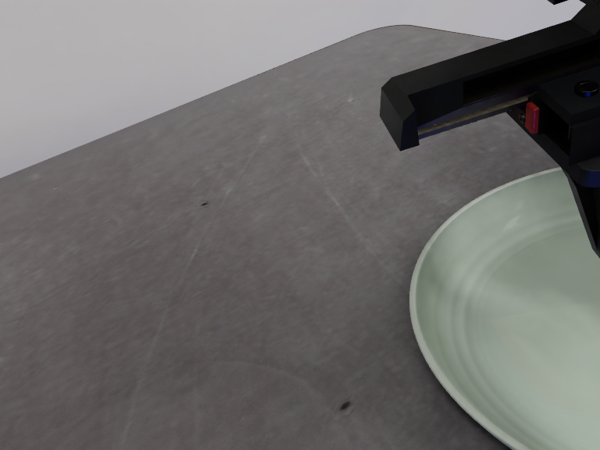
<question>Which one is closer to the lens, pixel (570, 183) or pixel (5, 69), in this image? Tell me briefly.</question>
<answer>Closer: pixel (570, 183)</answer>
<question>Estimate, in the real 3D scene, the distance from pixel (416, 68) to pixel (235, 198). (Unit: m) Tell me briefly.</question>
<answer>I get 0.265 m.</answer>
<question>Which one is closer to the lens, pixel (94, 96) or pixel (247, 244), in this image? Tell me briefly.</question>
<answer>Pixel (247, 244) sits closer.</answer>
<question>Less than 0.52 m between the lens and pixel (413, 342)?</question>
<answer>Yes.</answer>
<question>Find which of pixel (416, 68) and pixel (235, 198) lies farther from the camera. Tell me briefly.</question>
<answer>Pixel (416, 68) is further away.</answer>
